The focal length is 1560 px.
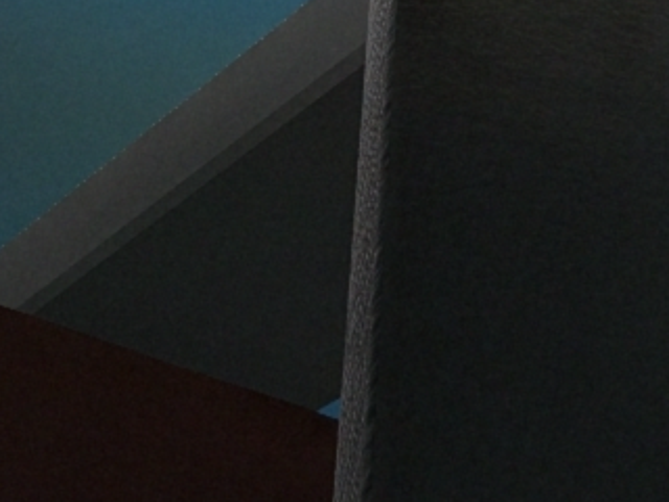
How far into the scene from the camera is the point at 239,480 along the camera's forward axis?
1.366ft

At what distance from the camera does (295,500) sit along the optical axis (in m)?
0.42

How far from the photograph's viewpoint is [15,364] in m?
0.42

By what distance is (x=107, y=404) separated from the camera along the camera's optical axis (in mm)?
421

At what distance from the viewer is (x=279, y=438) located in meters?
0.43

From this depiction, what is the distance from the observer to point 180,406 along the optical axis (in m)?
0.43

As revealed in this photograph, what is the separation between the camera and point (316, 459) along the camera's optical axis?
42.9 cm

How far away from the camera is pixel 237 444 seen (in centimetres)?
42.5

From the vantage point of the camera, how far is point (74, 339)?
17.06 inches

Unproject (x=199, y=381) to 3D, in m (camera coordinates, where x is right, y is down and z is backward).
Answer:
(-0.038, 0.036, -0.437)
